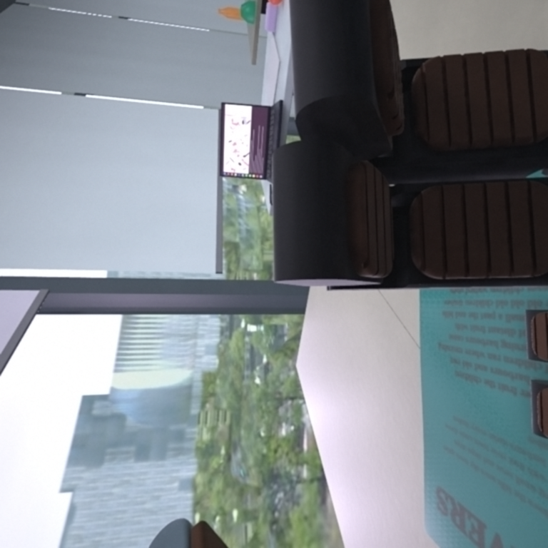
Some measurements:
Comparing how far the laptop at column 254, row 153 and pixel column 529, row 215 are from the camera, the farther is the laptop at column 254, row 153.
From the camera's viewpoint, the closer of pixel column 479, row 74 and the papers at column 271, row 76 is pixel column 479, row 74.
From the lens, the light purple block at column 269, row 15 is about 49 in away.
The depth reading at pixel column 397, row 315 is 15 in.
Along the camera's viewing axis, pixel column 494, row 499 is 7 in out.
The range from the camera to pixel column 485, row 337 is 7 in.
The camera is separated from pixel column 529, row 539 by 6 in.
